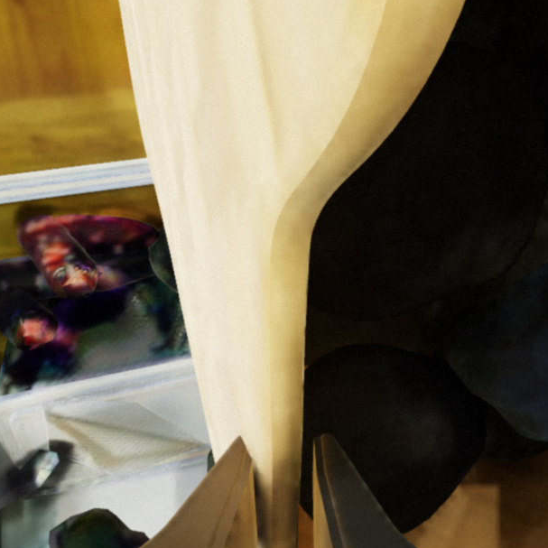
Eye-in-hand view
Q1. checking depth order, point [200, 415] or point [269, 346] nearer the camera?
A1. point [269, 346]

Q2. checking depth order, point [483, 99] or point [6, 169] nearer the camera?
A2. point [483, 99]

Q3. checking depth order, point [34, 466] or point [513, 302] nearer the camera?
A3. point [513, 302]

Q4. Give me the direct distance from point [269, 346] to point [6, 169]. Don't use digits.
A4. one hundred seventy centimetres

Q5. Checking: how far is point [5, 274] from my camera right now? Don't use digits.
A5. one hundred seventy-seven centimetres

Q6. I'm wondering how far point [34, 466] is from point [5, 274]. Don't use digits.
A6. forty-five centimetres

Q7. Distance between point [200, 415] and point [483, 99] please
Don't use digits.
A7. one hundred seventy-six centimetres

